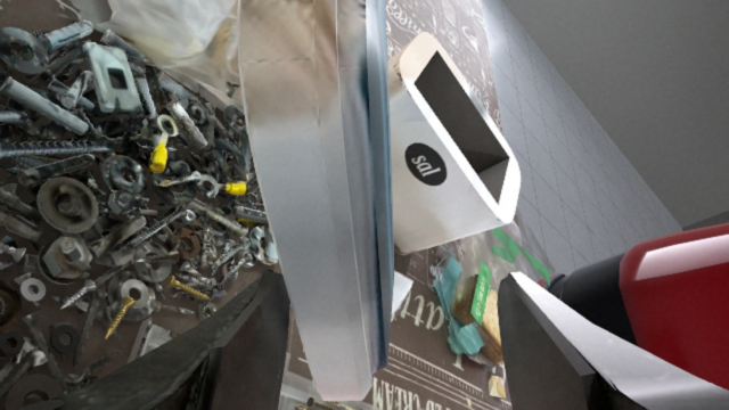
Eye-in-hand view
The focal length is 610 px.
<question>How much space is there between your fingertips and the washer at pixel (123, 289) (mm)? Number only.</question>
<answer>187</answer>
<question>Is the screw at pixel (92, 308) located on the left relative to the gripper in this image? Reply YES or NO.</question>
<answer>YES</answer>
<question>Is the screw at pixel (92, 308) still farther away than 140 millimeters along the line the tool tip is pointing? Reply YES or NO.</question>
<answer>NO</answer>
<question>Along the tool's pointing axis, how far past the tip is the spot at pixel (98, 46) (mm)? Number only.</question>
<answer>179</answer>
<question>gap between jaw tips and the spot at pixel (216, 189) (mm)? Number only.</question>
<answer>222</answer>
